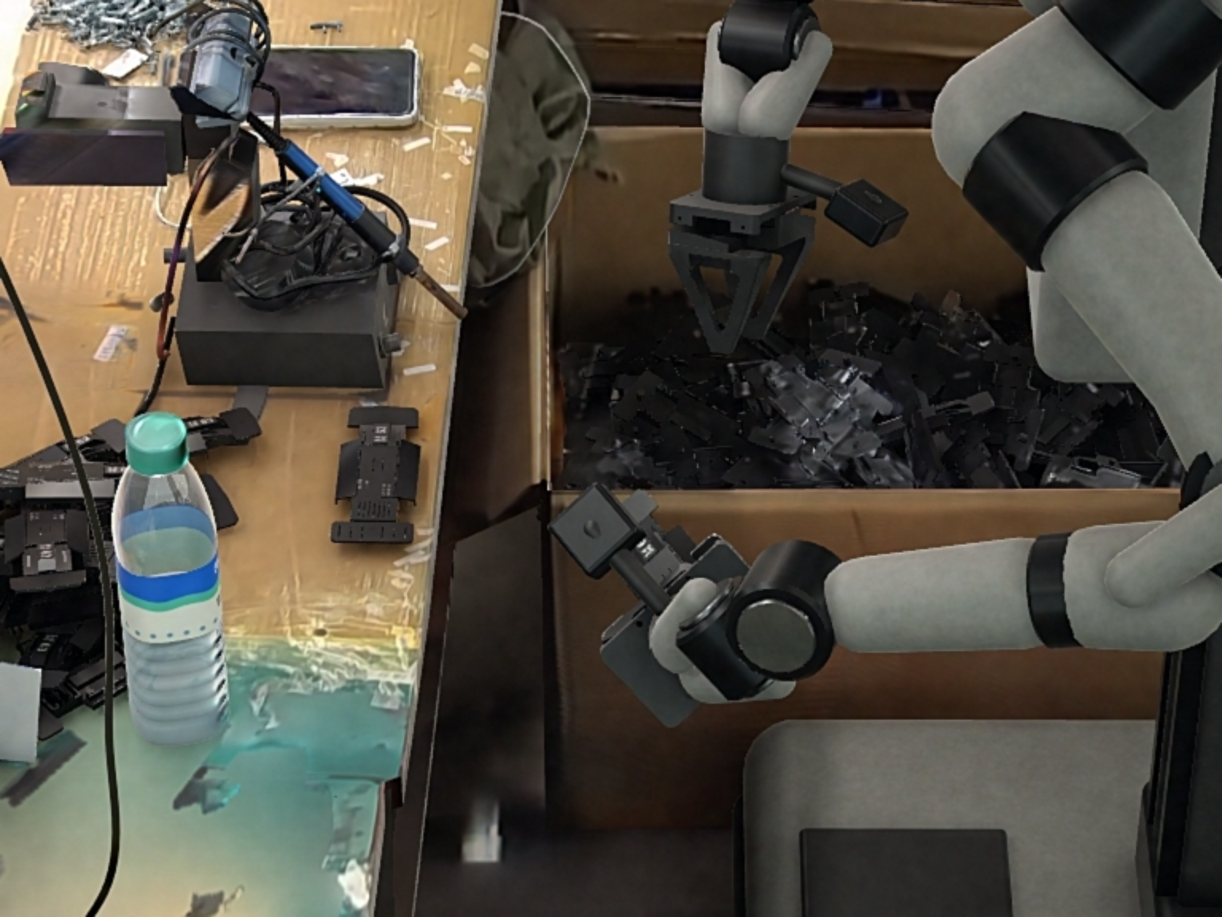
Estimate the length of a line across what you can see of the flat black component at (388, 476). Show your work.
Real size ≈ 5.0 cm
Endpoints: (337, 471), (418, 479)
Size in pixels = √((418 - 337)² + (479 - 471)²) = 81 px
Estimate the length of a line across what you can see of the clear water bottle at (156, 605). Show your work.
Real size ≈ 5.6 cm
Endpoints: (121, 609), (220, 600)
Size in pixels = √((220 - 121)² + (609 - 600)²) = 99 px
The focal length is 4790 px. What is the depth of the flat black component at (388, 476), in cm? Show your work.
Distance = focal length · real size / size in pixels = 4790 · 5.0 / 81 = 295.7 cm
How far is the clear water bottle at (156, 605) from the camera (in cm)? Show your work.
Distance = focal length · real size / size in pixels = 4790 · 5.6 / 99 = 270.9 cm
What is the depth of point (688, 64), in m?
3.852
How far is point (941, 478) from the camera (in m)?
3.680
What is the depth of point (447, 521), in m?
3.538
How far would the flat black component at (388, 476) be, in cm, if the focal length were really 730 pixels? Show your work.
Distance = focal length · real size / size in pixels = 730 · 5.0 / 81 = 45.1 cm
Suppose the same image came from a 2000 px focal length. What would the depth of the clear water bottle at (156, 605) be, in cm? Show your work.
Distance = focal length · real size / size in pixels = 2000 · 5.6 / 99 = 113.1 cm
